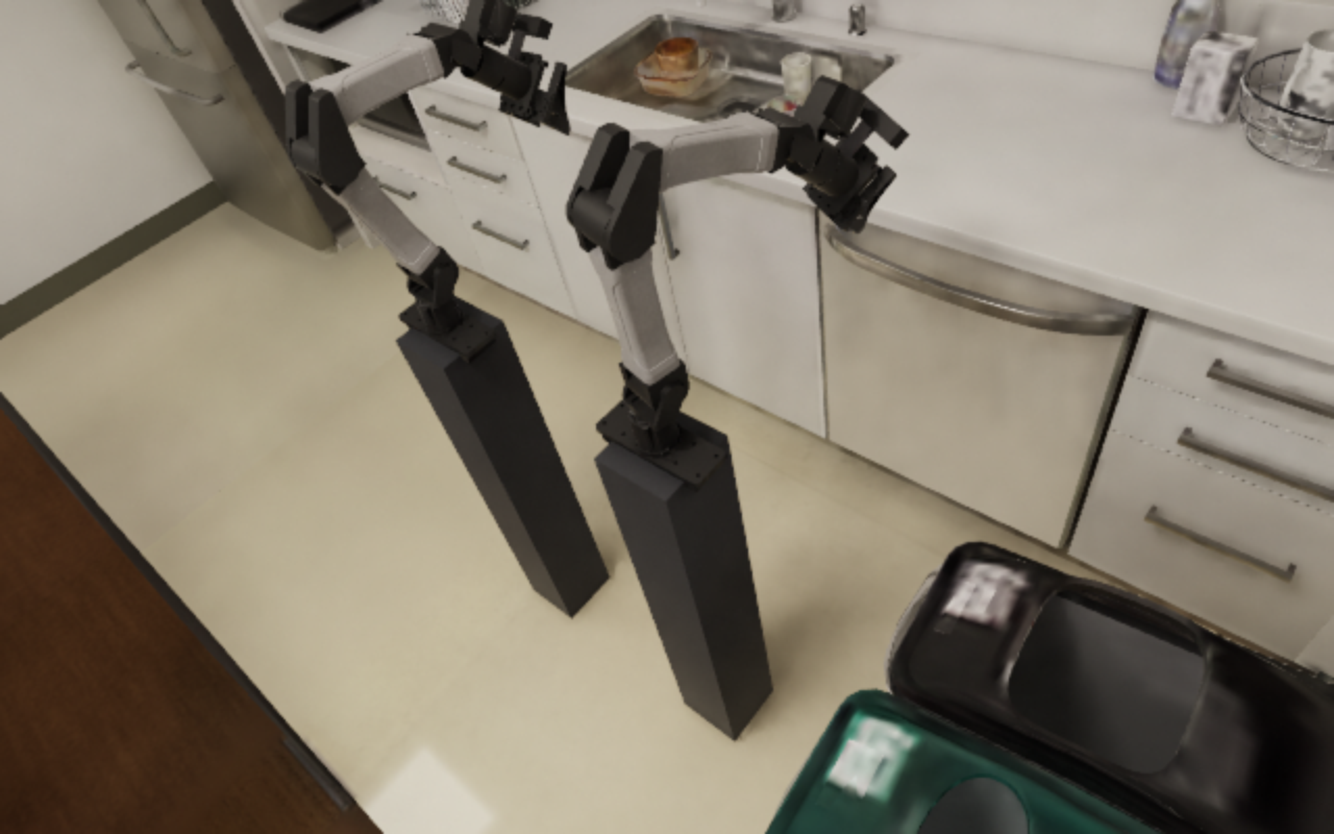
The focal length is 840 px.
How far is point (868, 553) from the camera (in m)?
2.024
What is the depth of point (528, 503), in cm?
173.1
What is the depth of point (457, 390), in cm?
145.6
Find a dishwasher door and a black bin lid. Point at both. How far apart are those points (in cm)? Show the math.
Dishwasher door: pixel (968, 378), depth ≈ 165.7 cm
Black bin lid: pixel (974, 614), depth ≈ 117.1 cm
Gap across the image ≈ 38.9 cm
Depth gap = 165.7 - 117.1 = 48.6 cm
Distance = √(gap across the image² + depth gap²) = √(38.9² + 48.6²) = 62.3 cm
